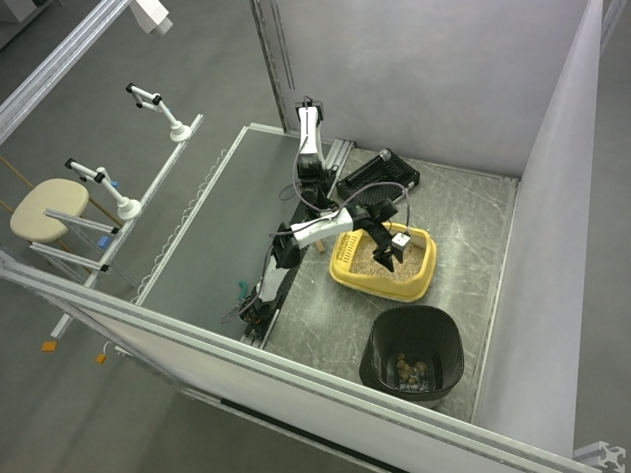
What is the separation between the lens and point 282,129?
2187 mm

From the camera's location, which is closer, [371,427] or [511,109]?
[371,427]

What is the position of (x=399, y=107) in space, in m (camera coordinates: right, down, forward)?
(0.340, -0.521, 1.820)

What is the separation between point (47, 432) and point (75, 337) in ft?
1.683

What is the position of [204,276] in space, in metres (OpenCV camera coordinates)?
(-0.445, 0.159, 1.803)

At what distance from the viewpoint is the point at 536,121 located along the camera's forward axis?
1645mm

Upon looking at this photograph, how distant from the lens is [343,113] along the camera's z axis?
1.958 m

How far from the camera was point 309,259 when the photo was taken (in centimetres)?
178.5

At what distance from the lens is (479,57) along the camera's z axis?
4.970 ft

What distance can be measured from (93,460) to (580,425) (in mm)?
2325

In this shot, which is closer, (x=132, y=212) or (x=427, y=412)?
(x=427, y=412)

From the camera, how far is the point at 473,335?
5.065 ft

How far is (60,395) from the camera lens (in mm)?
2433

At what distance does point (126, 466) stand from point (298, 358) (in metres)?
1.271

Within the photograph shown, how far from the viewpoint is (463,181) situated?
1.893 m

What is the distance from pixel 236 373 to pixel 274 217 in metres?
0.980
